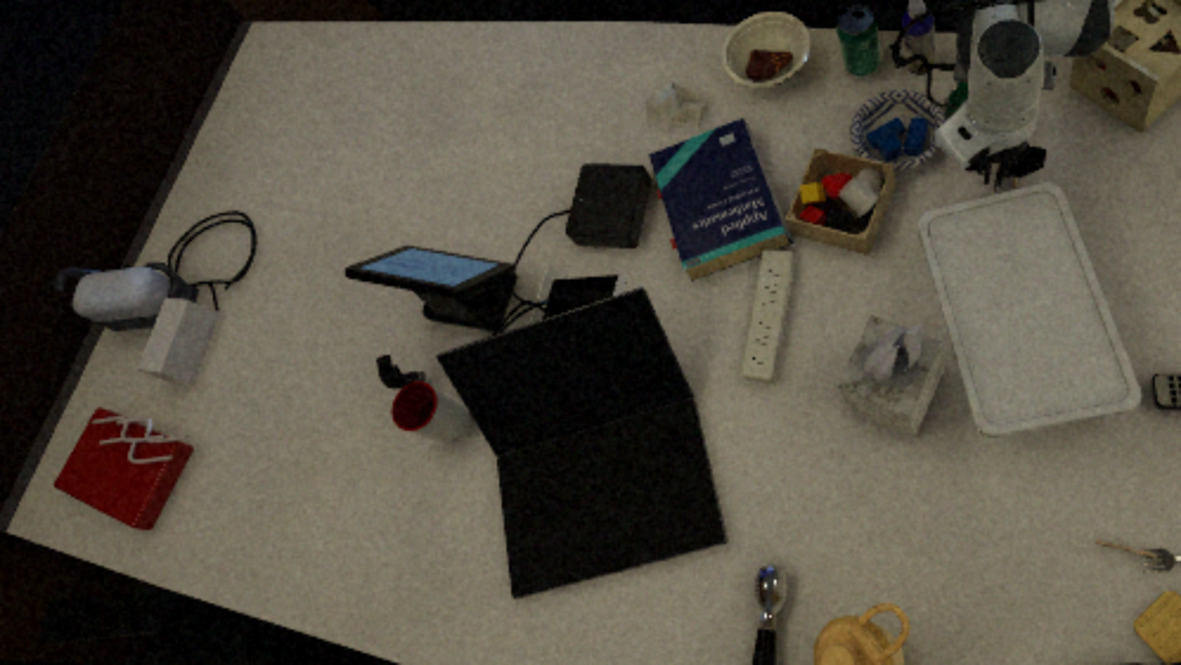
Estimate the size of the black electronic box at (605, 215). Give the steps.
Physical span ≈ 15.1 cm
Edge pixels: (599, 245), (618, 163)
Span in the image = √((618 − 599)² + (245 − 163)²) = 84 px
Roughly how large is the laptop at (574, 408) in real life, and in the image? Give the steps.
Physical span ≈ 38.4 cm
Edge pixels: (546, 319), (626, 570)
Span in the image = √((626 − 546)² + (570 − 319)²) = 263 px
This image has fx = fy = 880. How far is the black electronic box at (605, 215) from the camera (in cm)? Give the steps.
Distance from the camera = focal length × physical span ÷ span in the image = 880 × 15.1 ÷ 84 = 158.2 cm
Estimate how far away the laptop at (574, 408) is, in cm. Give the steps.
Distance from the camera = focal length × physical span ÷ span in the image = 880 × 38.4 ÷ 263 = 128.5 cm
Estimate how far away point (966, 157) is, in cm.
116.4
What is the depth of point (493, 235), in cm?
163.2
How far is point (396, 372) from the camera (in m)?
1.412
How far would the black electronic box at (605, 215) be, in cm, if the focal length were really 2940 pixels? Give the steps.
Distance from the camera = focal length × physical span ÷ span in the image = 2940 × 15.1 ÷ 84 = 528.5 cm
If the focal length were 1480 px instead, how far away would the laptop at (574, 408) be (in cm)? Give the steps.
Distance from the camera = focal length × physical span ÷ span in the image = 1480 × 38.4 ÷ 263 = 216.1 cm
